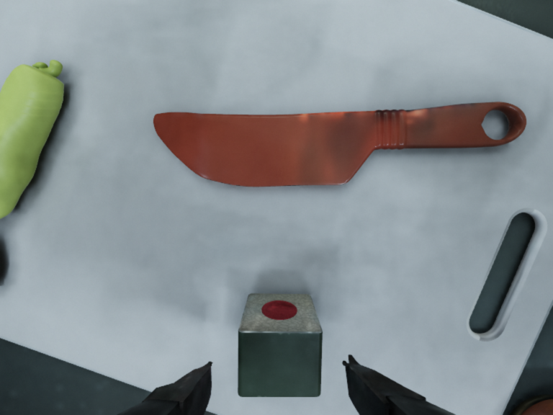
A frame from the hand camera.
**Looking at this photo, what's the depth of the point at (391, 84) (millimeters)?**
122 mm

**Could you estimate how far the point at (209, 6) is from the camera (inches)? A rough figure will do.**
5 in

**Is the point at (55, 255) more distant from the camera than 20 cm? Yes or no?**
no

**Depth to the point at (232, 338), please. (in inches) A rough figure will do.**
5 in

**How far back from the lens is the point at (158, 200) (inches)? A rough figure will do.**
5 in

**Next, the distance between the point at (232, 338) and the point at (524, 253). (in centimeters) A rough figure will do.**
18 cm

